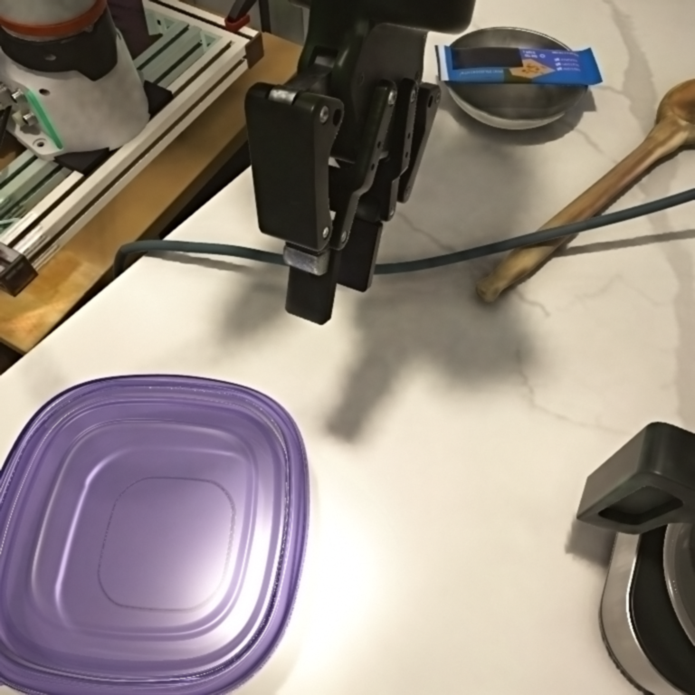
- Length of the straight line joining point column 601, row 422 and the lunch box near column 177, row 390 in centimetres?
- 28.0 cm
- What's the range from the camera to point column 451, row 71 in centimetres?
- 52.5 cm
- Which is closest to the camera between point column 654, row 647 and the blue snack bar packet near column 536, row 61?
- point column 654, row 647
- Need to know if point column 619, row 647 is further from the camera than the long wooden spoon near column 671, row 122.
- no
- How far off is the lunch box near column 177, row 390 from whoever took this picture in centimetres?
- 35.2 cm
